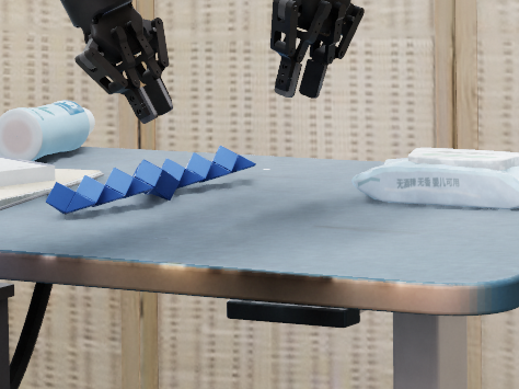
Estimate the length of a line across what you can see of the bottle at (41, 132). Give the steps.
True size ~ 5.8 cm
Edges: (37, 107), (45, 154)
Apparent size = sqrt((45 - 37)**2 + (154 - 107)**2) = 48 px
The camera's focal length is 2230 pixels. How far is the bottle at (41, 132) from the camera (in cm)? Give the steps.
Depth = focal length * true size / apparent size = 2230 * 5.8 / 48 = 269.5 cm
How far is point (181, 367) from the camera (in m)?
3.219
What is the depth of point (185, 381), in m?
3.218
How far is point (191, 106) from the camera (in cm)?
317.5
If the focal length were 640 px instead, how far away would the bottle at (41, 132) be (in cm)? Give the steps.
Depth = focal length * true size / apparent size = 640 * 5.8 / 48 = 77.3 cm
